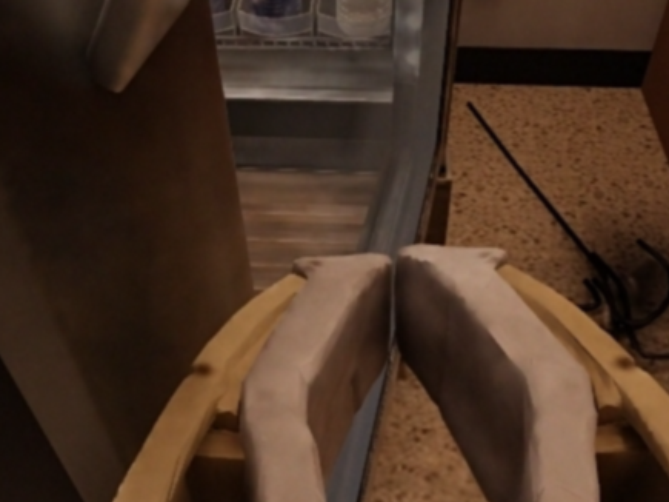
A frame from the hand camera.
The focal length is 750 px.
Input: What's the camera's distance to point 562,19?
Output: approx. 67.3 in
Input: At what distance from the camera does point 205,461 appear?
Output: approx. 4.0 in
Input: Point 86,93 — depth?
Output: approx. 3.5 in
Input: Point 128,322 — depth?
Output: approx. 4.3 in
